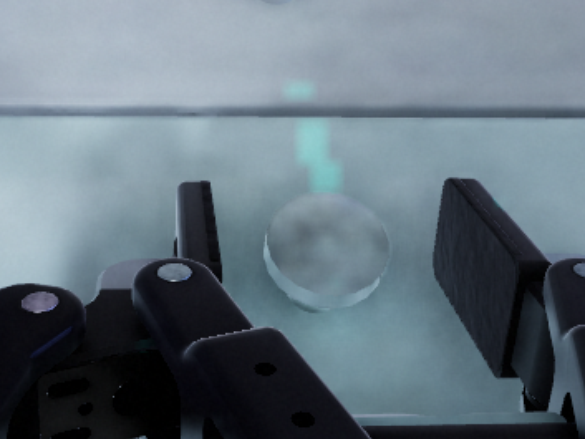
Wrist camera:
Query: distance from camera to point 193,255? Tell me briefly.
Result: Roughly 13.2 cm.
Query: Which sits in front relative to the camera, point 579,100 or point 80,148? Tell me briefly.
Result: Closer: point 80,148
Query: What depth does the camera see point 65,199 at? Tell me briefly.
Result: 18.5 cm.
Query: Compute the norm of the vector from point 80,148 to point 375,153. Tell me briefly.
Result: Straight line: 7.0 cm.
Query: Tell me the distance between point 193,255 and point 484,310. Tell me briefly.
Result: I'd say 5.2 cm.
